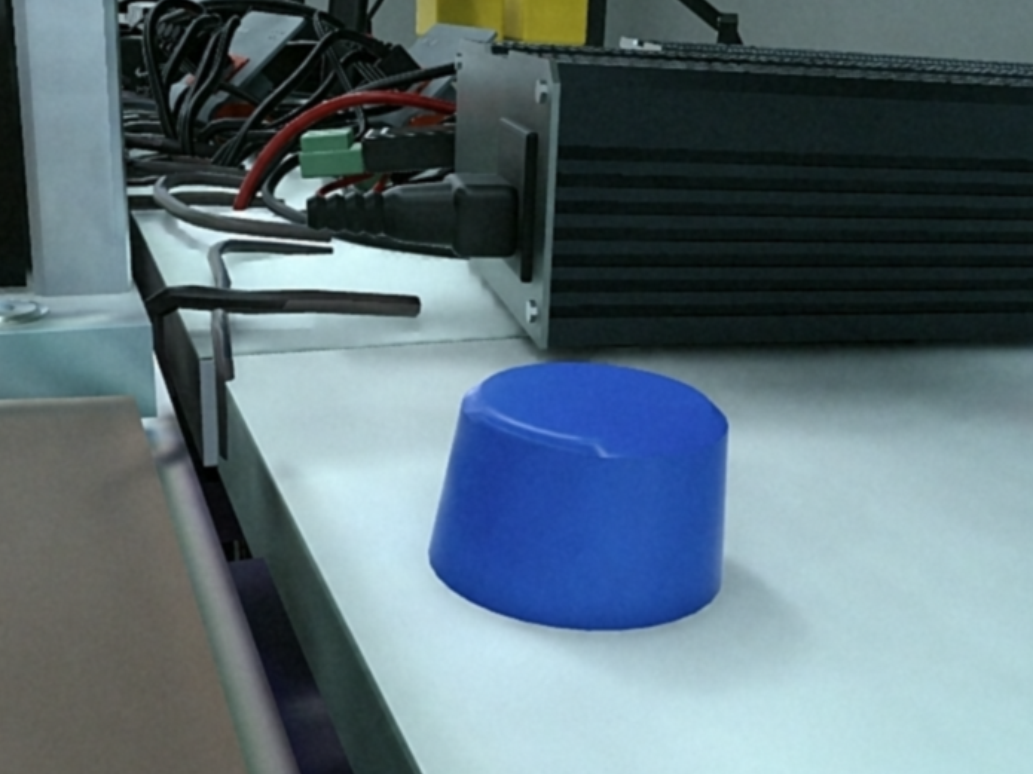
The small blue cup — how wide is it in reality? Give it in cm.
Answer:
3.7cm
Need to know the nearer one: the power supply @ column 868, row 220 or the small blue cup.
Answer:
The small blue cup
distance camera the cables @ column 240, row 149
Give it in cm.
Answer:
45.0cm
